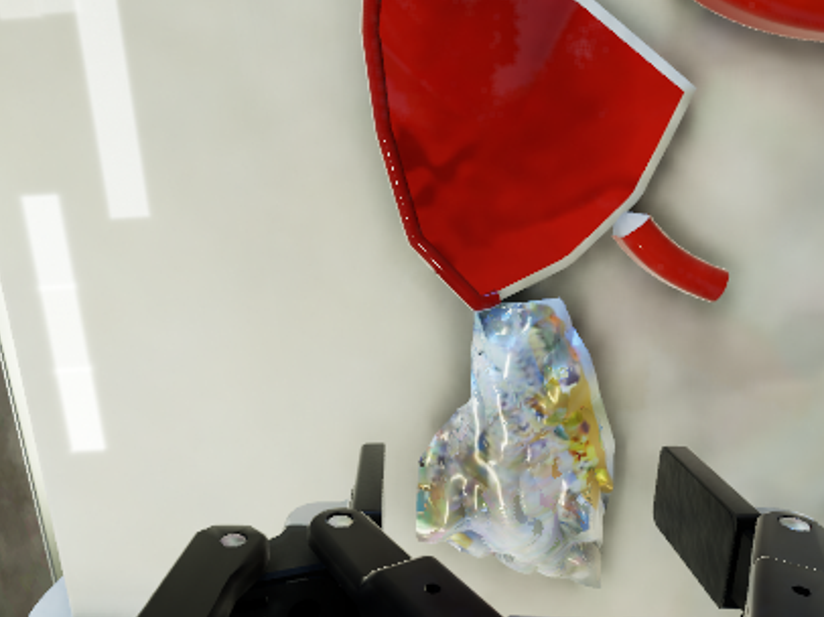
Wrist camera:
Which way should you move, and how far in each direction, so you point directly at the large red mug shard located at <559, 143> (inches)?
0.4 inches to the right; 3.3 inches up
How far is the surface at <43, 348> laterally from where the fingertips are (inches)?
5.4 inches to the left
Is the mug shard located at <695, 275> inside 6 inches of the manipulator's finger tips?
Yes
